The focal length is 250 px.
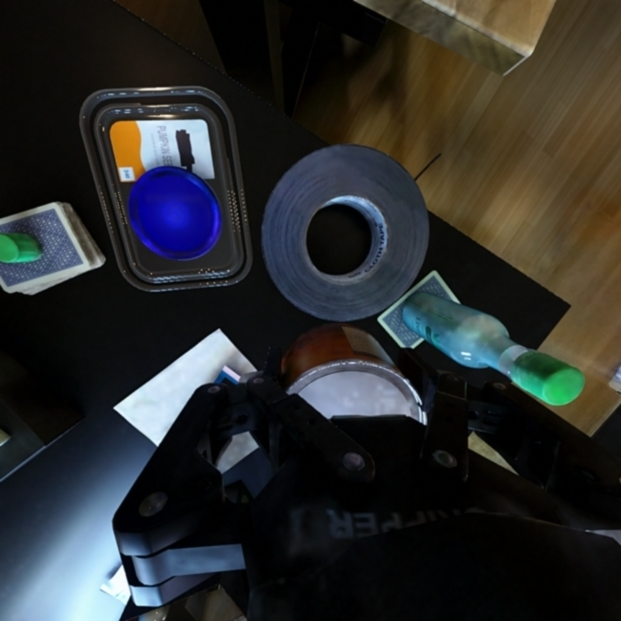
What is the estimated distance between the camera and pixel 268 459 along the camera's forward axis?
0.10 meters

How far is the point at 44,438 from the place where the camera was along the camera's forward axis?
261 mm

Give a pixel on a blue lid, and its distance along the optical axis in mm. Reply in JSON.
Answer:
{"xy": [173, 202], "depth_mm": 243}

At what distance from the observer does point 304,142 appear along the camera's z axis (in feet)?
0.81

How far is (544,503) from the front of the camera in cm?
6.4

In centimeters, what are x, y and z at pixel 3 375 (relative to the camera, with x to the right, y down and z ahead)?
(-32.6, 6.9, 26.4)

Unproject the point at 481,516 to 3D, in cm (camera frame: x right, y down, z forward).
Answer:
(2.5, 3.0, 3.6)

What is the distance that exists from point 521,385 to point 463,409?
0.10 meters

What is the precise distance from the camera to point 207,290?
0.906 ft

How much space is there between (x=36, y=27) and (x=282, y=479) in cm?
39.0

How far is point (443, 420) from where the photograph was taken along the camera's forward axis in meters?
0.08

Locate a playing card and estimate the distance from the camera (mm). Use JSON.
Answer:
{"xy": [16, 275], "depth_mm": 243}

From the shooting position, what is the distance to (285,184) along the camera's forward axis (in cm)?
21.1

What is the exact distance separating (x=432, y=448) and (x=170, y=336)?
0.29 meters

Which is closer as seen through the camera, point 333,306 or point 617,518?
point 617,518

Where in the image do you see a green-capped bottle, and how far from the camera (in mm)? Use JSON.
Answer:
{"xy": [444, 328], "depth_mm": 213}

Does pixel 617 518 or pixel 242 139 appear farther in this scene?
pixel 242 139

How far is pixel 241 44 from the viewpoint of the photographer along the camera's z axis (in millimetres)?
361

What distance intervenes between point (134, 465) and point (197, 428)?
353 mm
